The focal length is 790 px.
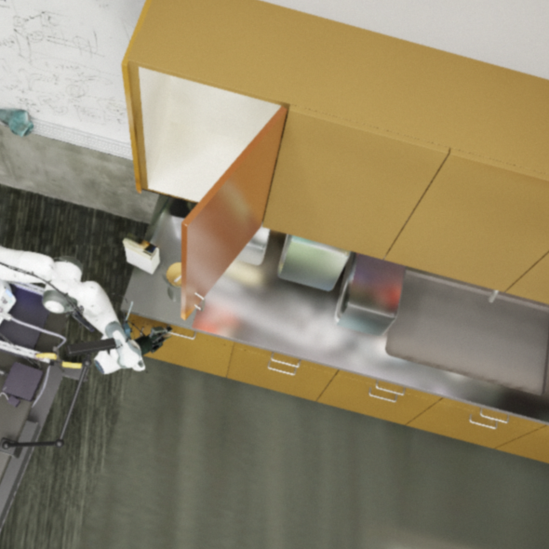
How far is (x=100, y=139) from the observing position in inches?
139.91

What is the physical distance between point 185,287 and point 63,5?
1136 mm

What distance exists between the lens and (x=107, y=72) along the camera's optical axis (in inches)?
121.18

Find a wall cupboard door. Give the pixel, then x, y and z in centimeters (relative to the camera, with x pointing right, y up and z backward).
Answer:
(201, 232), at (-20.1, 11.7, -218.5)

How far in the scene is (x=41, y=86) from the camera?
328.2 cm

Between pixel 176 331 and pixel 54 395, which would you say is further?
pixel 54 395

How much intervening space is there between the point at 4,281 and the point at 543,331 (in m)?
2.278

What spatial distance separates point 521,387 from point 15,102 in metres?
2.502

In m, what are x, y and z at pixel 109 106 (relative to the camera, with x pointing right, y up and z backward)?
(-0.688, 0.700, -3.301)

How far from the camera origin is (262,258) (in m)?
3.317

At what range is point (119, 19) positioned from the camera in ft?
9.080

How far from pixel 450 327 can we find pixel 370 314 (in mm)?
507

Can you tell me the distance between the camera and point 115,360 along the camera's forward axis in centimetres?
307.1

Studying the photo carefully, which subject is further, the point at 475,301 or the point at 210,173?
the point at 475,301

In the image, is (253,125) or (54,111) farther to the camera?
(54,111)

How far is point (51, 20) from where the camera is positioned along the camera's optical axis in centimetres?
286.3

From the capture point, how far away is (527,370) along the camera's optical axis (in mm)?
3385

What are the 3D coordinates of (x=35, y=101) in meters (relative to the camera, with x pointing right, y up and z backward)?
(-1.025, 0.742, -3.407)
